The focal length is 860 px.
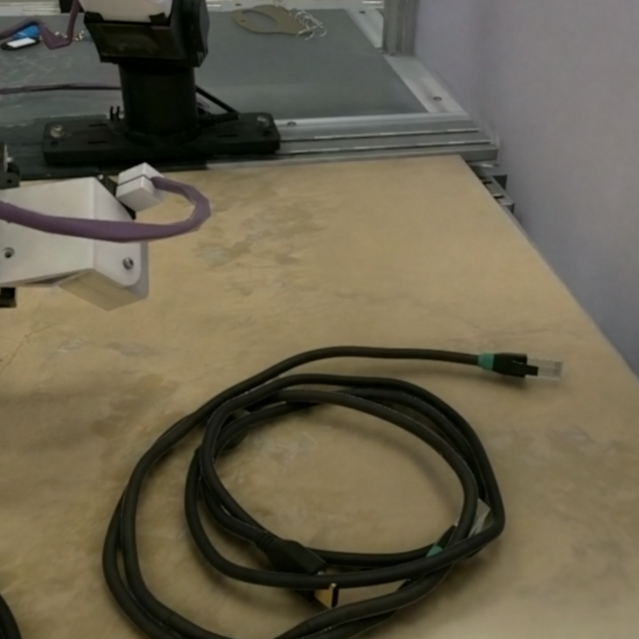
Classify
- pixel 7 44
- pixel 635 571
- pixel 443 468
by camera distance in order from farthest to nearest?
pixel 7 44
pixel 443 468
pixel 635 571

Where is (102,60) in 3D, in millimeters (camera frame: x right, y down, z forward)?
(-176, -211, 720)

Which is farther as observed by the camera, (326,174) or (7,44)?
(7,44)

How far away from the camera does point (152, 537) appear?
0.394 meters

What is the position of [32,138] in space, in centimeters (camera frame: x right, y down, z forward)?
(-25.2, -15.9, 78.0)

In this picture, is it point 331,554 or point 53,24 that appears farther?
point 53,24

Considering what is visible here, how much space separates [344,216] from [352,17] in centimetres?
58.1

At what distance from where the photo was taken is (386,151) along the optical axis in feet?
2.550

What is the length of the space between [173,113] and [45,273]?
36.4 centimetres

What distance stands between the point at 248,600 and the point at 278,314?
22.6 cm

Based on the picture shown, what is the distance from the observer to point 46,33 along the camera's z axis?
0.725 m

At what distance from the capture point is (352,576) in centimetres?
35.0

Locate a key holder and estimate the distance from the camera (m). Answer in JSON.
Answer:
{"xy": [289, 19], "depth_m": 1.128}

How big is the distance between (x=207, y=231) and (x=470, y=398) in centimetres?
26.2

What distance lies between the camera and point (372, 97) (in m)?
0.888

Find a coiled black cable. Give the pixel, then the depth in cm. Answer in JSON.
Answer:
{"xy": [312, 583], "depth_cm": 34.8}

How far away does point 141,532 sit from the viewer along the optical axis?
0.397 metres

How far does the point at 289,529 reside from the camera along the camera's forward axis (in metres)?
0.397

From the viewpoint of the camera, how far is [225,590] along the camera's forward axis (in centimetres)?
36.8
